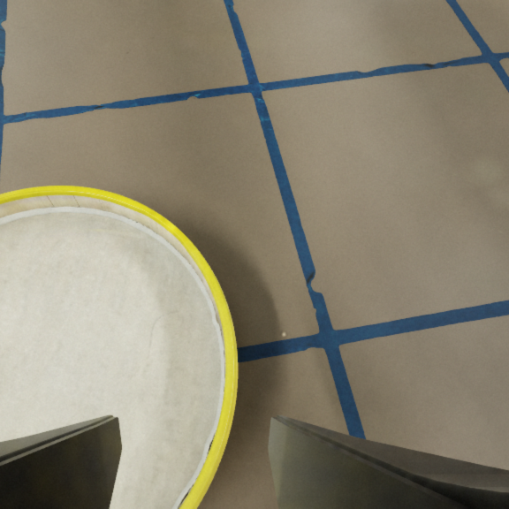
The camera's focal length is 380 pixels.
**Question:** The spot at (x=51, y=328), left of the hand or right of it?
**Answer:** Left.

**Question:** Vertical misalignment, gripper frame, to the spot at (x=325, y=157): how much and which way?
**Answer:** 2.0 cm up.

**Question:** If I wanted my jaws lined up with the spot at (x=325, y=157), how far would I slide sideways?
**Answer:** 10.8 cm right.

**Question:** How much do the fingers need to go left or right to get in line with the spot at (x=479, y=151)?
**Answer:** 24.3 cm right.

**Question:** How much more must the gripper move forward for its fingers to be level with the spot at (x=51, y=328)?
**Answer:** 13.3 cm.

**Question:** Would the hand remain short of the spot at (x=479, y=151) following a 60 cm forward move along its axis?
**Answer:** No.

